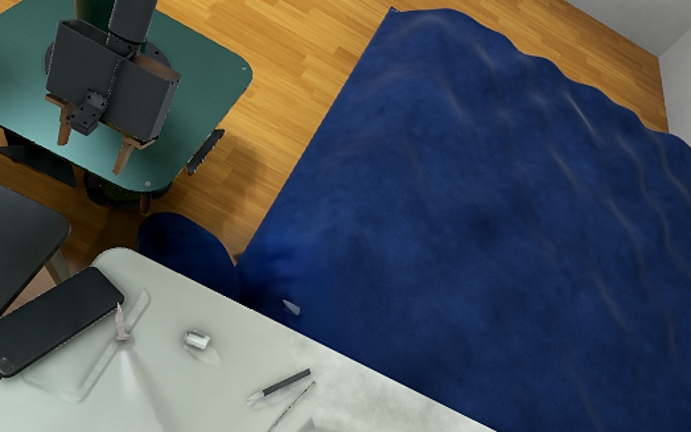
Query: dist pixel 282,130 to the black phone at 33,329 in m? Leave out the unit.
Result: 0.98
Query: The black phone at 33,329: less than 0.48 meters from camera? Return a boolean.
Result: False
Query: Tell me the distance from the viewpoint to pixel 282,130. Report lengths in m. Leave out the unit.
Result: 1.55
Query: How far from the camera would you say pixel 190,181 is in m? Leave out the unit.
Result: 1.33
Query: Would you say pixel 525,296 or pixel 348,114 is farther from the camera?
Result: pixel 348,114
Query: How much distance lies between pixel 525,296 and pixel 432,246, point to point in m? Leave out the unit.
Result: 0.27
